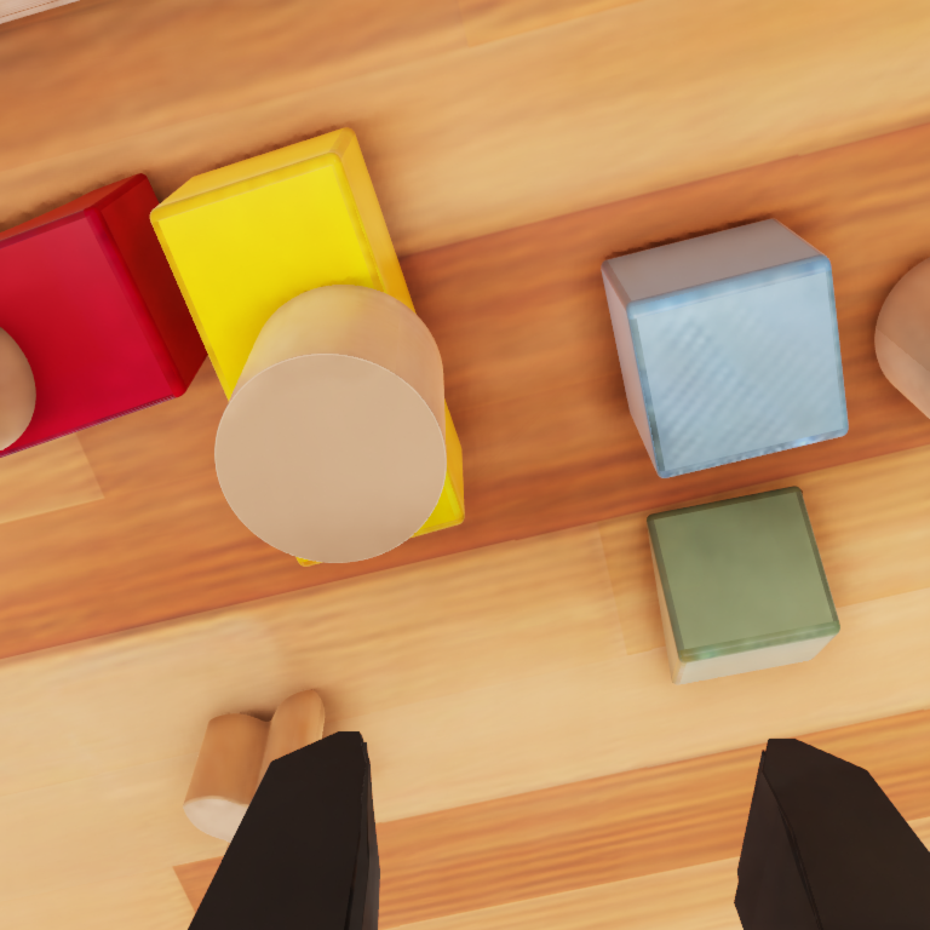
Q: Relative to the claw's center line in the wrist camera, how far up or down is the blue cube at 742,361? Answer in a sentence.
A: The gripper's vertical error to the blue cube at 742,361, expressed in its own frame, is 1.1 inches up.
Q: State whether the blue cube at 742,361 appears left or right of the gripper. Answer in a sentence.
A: The blue cube at 742,361 is positioned to the gripper's right.
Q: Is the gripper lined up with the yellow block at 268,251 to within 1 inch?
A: nope
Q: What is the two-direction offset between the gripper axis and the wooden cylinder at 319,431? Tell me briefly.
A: Move the gripper 1.1 inches left and 1.3 inches up.
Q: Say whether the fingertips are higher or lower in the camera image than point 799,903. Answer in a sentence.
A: In the camera image, the fingertips appear higher than point 799,903.
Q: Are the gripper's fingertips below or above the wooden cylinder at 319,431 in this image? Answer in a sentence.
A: The gripper's fingertips appear below the wooden cylinder at 319,431 in the image.
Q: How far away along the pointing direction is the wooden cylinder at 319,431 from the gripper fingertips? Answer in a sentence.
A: Along the tool axis, the wooden cylinder at 319,431 sits beyond the tool tip by 1.1 inches.
